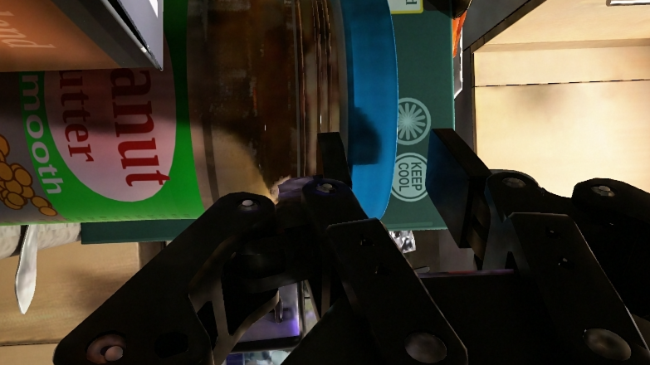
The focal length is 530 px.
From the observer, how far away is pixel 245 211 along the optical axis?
115 millimetres

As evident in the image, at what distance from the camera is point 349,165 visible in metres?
0.179

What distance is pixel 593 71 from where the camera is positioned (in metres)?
1.195

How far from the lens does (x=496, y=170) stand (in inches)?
5.75

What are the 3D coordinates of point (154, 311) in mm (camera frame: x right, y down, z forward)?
(-28, 21, 85)

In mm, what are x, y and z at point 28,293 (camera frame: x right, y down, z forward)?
(-180, 67, 311)

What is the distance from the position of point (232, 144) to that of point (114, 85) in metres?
0.044

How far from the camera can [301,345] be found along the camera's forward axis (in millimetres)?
84

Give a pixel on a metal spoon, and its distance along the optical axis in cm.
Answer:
[29,261], 31.0 cm

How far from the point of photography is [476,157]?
14.7 centimetres

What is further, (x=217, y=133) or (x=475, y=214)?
(x=217, y=133)

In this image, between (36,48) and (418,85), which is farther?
(418,85)

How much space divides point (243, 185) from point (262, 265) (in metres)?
0.077

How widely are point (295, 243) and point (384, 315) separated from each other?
0.149 ft

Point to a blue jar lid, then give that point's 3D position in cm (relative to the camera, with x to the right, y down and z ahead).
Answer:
(368,101), at (1.4, -2.6, 17.1)

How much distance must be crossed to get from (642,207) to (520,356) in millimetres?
56

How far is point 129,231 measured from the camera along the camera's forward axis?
0.401m

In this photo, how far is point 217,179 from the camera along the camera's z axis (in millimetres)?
192
